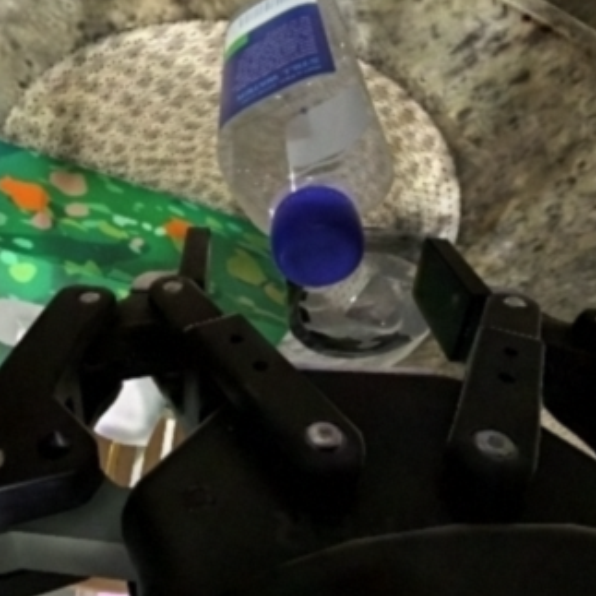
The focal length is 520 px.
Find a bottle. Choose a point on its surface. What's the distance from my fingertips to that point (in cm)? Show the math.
Where the fingertips would meet: pixel (312, 251), depth ≈ 17.4 cm
Bottle: pixel (299, 120), depth ≈ 17.8 cm
Ahead = object depth - fingertip depth = 17.8 - 17.4 = 0.4 cm
Right of the fingertips ≈ -0.3 cm
Down from the fingertips ≈ -4.5 cm
Straight-line distance = sqrt(ahead^2 + right^2 + down^2) = sqrt(0.4^2 + (-0.3)^2 + (-4.5)^2) = 4.5 cm
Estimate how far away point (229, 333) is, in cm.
9.9
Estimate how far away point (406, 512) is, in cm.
7.4
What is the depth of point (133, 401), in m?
0.320
